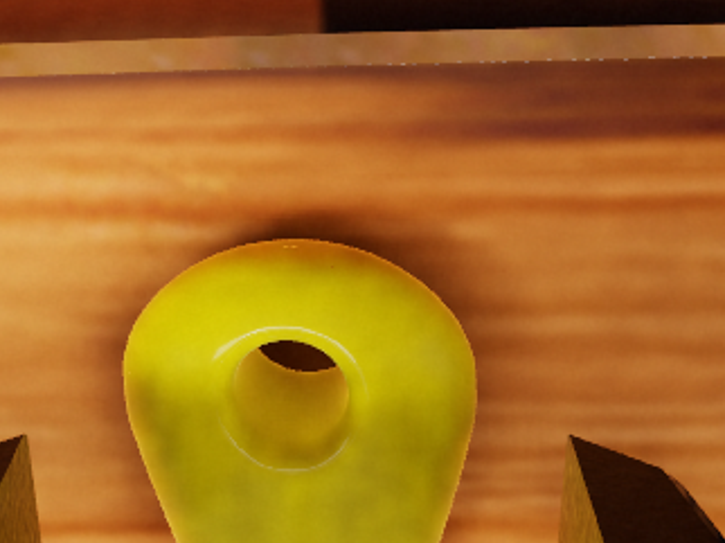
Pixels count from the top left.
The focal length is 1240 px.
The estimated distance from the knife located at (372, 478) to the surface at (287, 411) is 1 cm.
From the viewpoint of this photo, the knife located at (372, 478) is 11 cm away.
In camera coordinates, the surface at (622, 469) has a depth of 10 cm.
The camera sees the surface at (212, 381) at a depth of 11 cm.
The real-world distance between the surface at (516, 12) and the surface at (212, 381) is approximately 4 cm.
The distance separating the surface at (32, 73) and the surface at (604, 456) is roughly 5 cm.
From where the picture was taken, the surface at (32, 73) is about 9 cm away.
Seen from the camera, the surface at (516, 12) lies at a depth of 9 cm.
